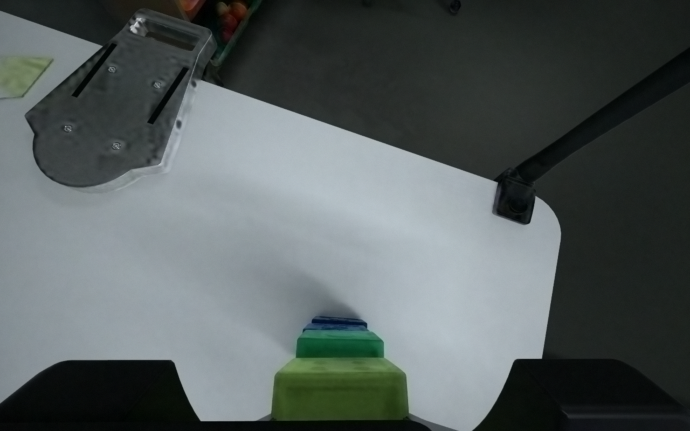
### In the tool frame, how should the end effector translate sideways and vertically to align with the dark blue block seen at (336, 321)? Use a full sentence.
To center the dark blue block seen at (336, 321) on the tool axis, the gripper moves 0.1 centimeters to the left and 4.6 centimeters down.

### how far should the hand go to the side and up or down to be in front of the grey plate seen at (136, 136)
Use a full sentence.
For the TCP to aim directly at the grey plate, the required in-plane correction is 25.3 centimeters to the left and 12.7 centimeters up.

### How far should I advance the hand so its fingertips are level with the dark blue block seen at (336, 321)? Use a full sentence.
The remaining forward travel before the fingers are even with the dark blue block seen at (336, 321) is 13.5 centimeters.

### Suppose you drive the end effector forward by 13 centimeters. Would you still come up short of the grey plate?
yes

